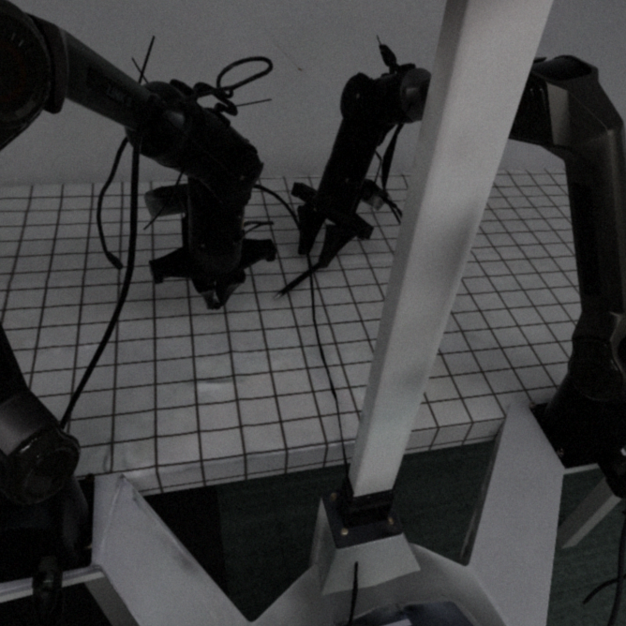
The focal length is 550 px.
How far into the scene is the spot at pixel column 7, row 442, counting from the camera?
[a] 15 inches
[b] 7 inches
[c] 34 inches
a
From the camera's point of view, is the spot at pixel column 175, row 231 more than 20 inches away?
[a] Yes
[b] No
a
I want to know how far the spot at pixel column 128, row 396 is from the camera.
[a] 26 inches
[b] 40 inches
a
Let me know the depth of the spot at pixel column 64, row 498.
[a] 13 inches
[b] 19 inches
b
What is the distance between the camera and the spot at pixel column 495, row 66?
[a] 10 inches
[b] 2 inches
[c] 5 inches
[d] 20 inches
a
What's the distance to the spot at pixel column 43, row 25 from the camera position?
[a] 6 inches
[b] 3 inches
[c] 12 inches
c
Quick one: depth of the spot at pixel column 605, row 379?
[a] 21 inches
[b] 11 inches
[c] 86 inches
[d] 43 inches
a
